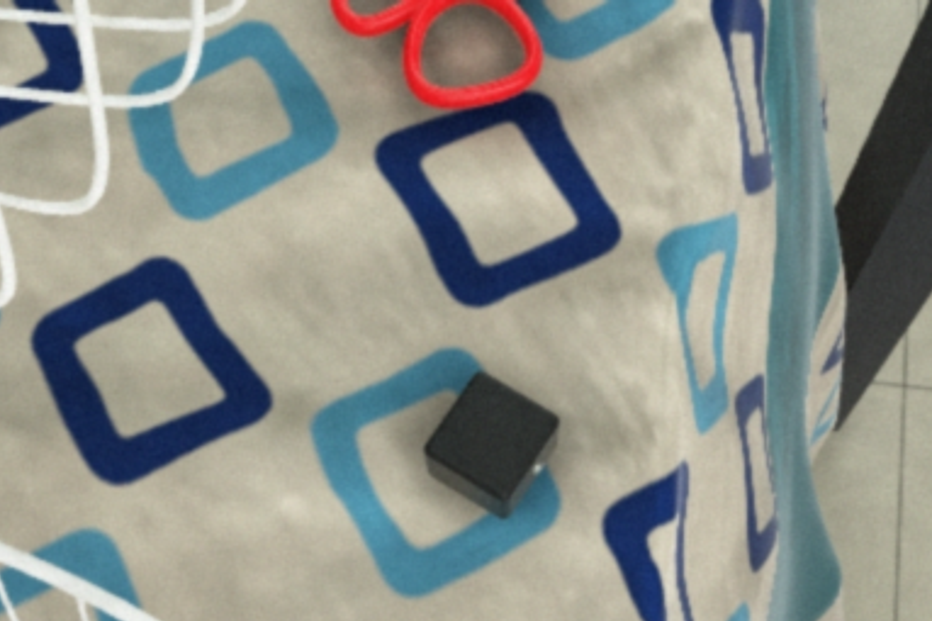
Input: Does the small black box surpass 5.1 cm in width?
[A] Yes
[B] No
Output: [B] No
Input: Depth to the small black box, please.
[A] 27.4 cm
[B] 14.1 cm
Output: [A] 27.4 cm
